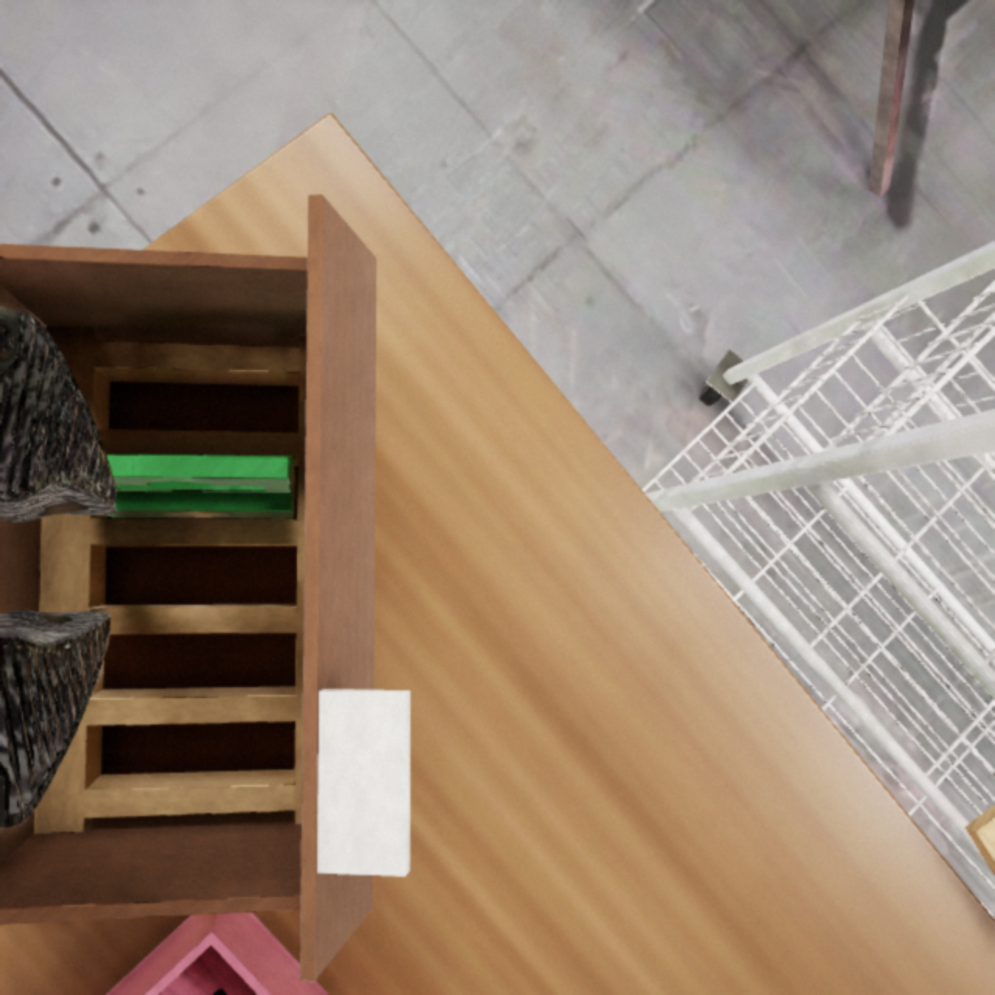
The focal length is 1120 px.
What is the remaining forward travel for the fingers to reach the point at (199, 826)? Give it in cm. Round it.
18
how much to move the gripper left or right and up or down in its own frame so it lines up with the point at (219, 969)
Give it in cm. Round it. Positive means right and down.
(-5, +14)
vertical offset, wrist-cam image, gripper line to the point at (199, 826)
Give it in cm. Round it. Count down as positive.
+9
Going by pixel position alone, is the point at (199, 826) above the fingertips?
no
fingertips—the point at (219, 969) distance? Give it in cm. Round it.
25
